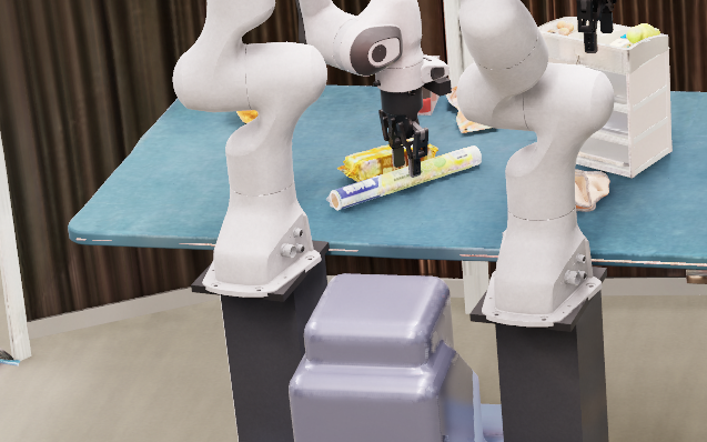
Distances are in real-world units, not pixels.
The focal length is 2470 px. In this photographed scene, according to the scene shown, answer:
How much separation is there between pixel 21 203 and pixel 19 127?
7.16 inches

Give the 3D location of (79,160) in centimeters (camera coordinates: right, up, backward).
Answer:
(-60.7, 13.4, -547.2)

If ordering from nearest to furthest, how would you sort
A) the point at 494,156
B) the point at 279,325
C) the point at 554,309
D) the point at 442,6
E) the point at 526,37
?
the point at 526,37 → the point at 554,309 → the point at 279,325 → the point at 494,156 → the point at 442,6

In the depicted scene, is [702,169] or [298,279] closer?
[298,279]

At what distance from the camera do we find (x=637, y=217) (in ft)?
14.081

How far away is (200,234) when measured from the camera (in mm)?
4385

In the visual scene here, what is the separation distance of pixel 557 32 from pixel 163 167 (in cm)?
79.4

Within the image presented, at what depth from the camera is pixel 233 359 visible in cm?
430.7

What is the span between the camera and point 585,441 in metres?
4.124

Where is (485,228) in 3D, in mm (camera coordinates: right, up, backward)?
(230, -13, -4306)

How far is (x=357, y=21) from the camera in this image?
4.286 m

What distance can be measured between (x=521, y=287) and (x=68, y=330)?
1.901m

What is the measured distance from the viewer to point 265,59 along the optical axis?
4.076 meters

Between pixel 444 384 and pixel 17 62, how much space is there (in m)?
1.734

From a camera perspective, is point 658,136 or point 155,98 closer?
point 658,136

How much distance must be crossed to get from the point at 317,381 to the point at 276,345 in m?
0.307

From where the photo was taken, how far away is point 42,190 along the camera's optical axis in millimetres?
5476

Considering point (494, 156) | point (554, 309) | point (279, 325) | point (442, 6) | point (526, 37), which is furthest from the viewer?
point (442, 6)

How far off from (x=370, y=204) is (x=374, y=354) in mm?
533

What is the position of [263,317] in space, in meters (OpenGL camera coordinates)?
(-0.154, -0.165, -4.244)

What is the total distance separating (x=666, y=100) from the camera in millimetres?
4478

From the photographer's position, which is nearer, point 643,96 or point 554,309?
point 554,309

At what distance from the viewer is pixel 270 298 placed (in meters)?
4.131
